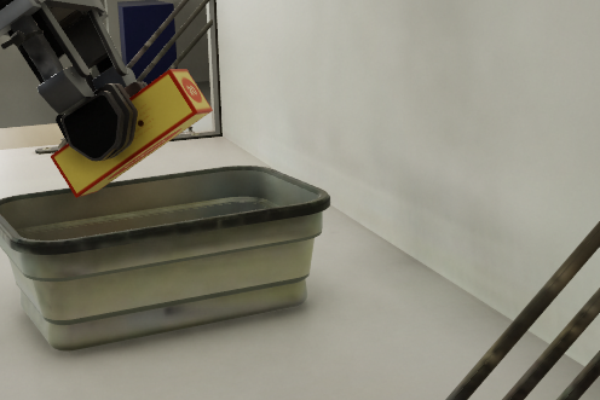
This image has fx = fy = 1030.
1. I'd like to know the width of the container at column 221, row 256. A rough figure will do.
6 inches
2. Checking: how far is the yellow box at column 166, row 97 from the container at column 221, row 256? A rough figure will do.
3 inches
